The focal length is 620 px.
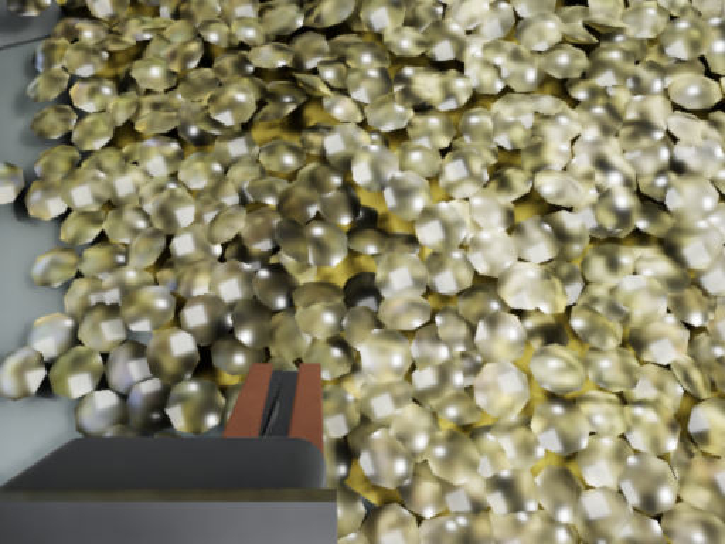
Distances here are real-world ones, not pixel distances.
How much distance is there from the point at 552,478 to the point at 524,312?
3.9 centimetres

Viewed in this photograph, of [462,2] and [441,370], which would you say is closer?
[441,370]

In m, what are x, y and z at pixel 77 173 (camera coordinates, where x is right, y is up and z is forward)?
(-0.075, 0.026, 0.163)

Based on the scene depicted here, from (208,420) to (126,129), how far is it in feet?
0.30

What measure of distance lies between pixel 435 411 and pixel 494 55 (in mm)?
93

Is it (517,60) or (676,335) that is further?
(517,60)

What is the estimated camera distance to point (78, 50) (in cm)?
17.8

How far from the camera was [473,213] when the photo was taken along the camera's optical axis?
0.15 meters

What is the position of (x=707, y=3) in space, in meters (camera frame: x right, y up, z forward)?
(0.094, 0.073, 0.168)

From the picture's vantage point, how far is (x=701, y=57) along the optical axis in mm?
170

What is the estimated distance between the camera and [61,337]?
150 millimetres

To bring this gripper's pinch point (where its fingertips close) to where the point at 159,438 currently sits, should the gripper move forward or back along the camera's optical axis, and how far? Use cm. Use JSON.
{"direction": "back", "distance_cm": 7.4}

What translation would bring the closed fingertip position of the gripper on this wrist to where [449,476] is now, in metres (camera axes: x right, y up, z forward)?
(0.034, -0.014, 0.006)

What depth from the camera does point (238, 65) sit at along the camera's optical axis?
0.572ft

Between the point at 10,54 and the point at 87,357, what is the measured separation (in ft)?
0.36

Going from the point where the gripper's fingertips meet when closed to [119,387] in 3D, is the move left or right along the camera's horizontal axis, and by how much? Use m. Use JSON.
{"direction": "left", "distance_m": 0.042}

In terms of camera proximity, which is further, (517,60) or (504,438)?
(517,60)

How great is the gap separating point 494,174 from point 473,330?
0.04 metres

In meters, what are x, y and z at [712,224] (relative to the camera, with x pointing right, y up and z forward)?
(0.083, 0.011, 0.146)

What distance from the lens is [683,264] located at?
5.61 inches

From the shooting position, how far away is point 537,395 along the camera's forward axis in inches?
5.73

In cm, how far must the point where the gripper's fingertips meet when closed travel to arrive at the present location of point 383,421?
2.4

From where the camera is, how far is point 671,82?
160mm

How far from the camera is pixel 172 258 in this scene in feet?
0.53

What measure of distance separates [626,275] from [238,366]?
9.1cm
